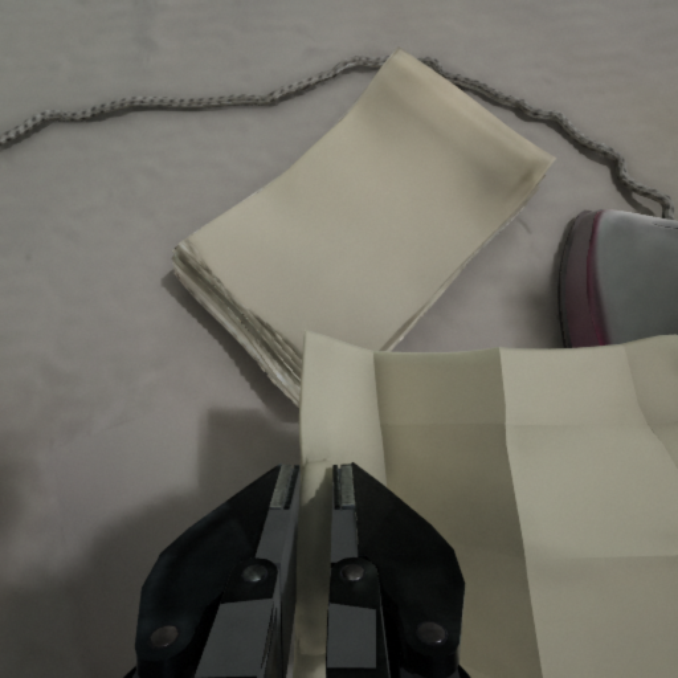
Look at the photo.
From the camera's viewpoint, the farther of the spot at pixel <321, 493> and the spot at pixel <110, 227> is the spot at pixel <110, 227>.
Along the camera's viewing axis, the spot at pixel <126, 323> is 25.1cm out.
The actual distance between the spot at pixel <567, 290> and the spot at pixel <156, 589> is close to 25.5cm.
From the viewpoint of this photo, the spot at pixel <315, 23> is 32.1cm away.
